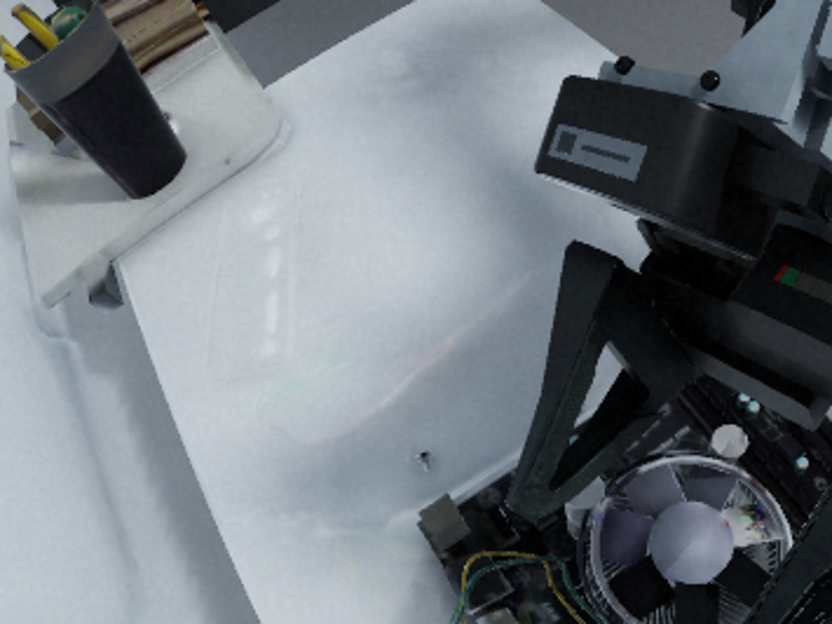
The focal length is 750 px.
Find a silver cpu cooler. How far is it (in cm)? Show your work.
Position in the image: (671, 531)
Endpoints: (583, 590), (782, 511)
Apparent span = √((782 - 583)² + (590 - 511)²) = 214 px
Actual span ≈ 9.5 cm
Depth = focal length × actual span / apparent span = 750 × 9.5 / 214 = 33.3 cm
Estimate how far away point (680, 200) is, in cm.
12.9
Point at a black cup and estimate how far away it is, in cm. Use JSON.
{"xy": [106, 104], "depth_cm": 47.0}
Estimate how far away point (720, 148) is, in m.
0.129
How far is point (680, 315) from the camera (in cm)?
23.4
